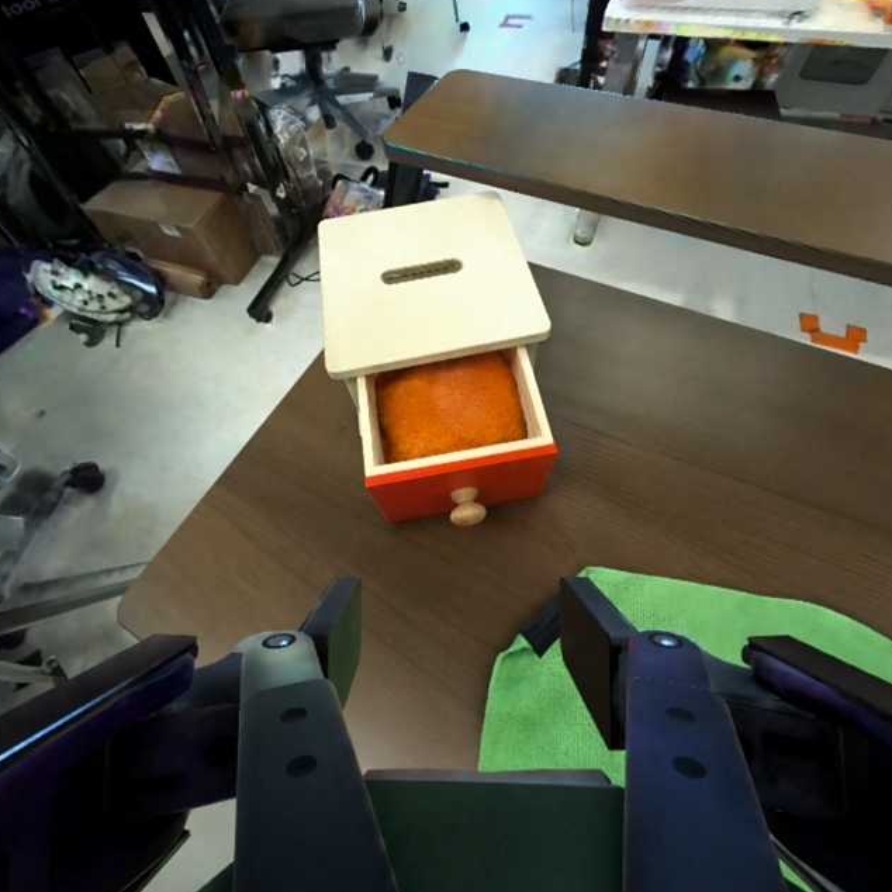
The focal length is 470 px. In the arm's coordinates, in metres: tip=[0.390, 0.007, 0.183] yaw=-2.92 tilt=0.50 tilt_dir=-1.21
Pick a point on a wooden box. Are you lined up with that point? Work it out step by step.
Wooden box: pixel (476, 277)
Spot straight below the gripper: (472, 655)
Offset right in the picture ≈ 0.012 m
Offset up in the picture ≈ 0.224 m
Picture right, in the arm's axes = (cos(yaw), sin(yaw)) = (cos(-2.92), sin(-2.92)) = (-0.976, -0.220)
Picture up, in the arm's axes = (-sin(yaw), cos(yaw)) = (0.220, -0.976)
Move = offset right × picture right + offset up × picture up = 0.012 × (-0.976, -0.220) + 0.224 × (0.220, -0.976) = (0.038, -0.221) m
Target = tip + move = (0.390, 0.007) + (0.038, -0.221) = (0.428, -0.214) m
Length of the move = √(0.038² + (-0.221)²) = 0.224 m
Lined up (within 0.02 m)? 0.224 ≥ 0.02, so no
